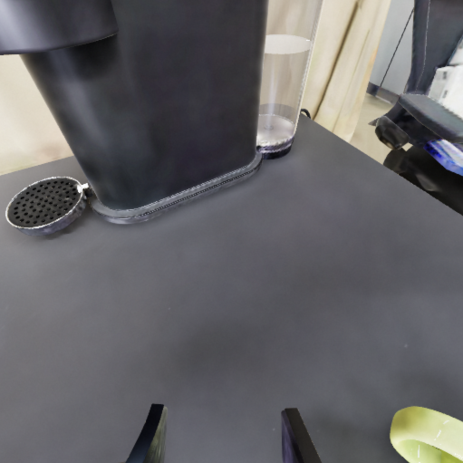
the point at (179, 358) left or right of hand: Left.
axial distance tip to the point at (265, 200): 22.9 cm.
Tool tip up/down in camera frame to the black round drip tray at (45, 213): Up.
the black round drip tray at (45, 213) left-right offset from the fingertips: 21.0 cm left.
